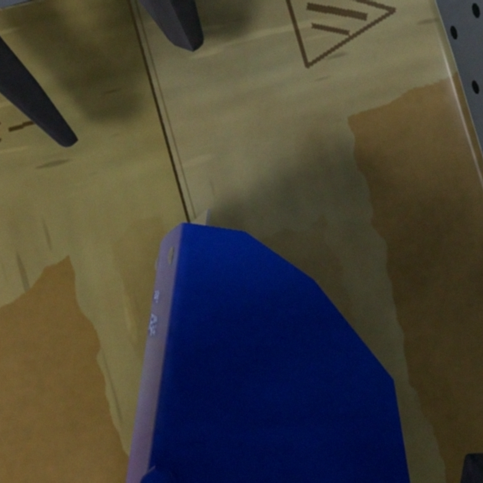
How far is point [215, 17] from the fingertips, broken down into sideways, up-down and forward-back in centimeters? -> Right: 0.2 centimetres, up: 4.3 centimetres and forward: 11.2 centimetres.
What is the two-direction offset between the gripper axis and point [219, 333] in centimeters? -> Right: 0.1 centimetres and up: 1.3 centimetres.
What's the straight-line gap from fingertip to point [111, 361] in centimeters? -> Around 7.7 centimetres.
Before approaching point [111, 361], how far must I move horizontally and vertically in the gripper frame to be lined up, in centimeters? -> Left: 2.4 centimetres and down: 2.7 centimetres.
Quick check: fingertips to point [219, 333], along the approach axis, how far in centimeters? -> Around 2.0 centimetres.
